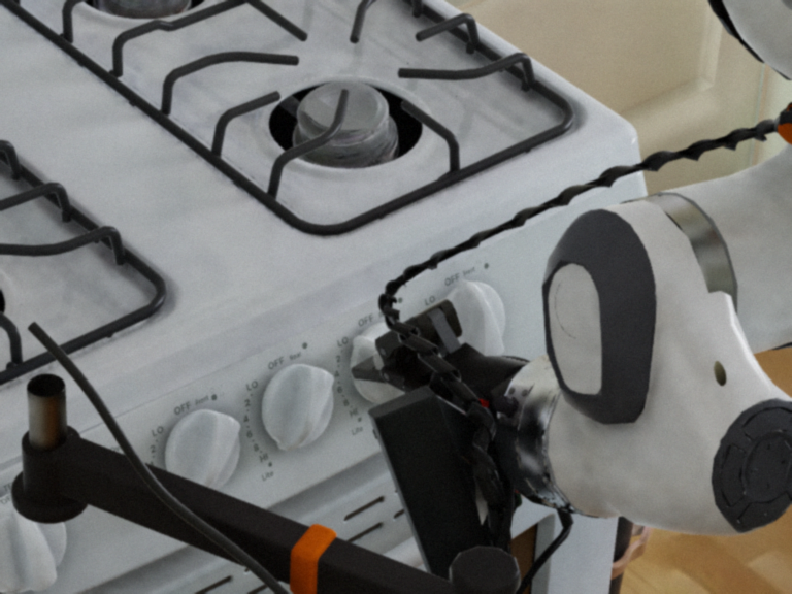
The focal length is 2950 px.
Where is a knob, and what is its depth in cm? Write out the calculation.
Position in the image: (293, 425)
Edges: (295, 448), (299, 364)
Size in the image = sqrt((299 - 295)^2 + (448 - 364)^2) = 84 px
Real size ≈ 5.1 cm
Depth = focal length * real size / size in the image = 2950 * 5.1 / 84 = 179.1 cm
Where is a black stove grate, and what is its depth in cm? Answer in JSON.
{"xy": [57, 198], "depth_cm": 185.2}
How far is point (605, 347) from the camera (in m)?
1.502
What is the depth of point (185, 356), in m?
1.752
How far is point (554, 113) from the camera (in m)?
1.976
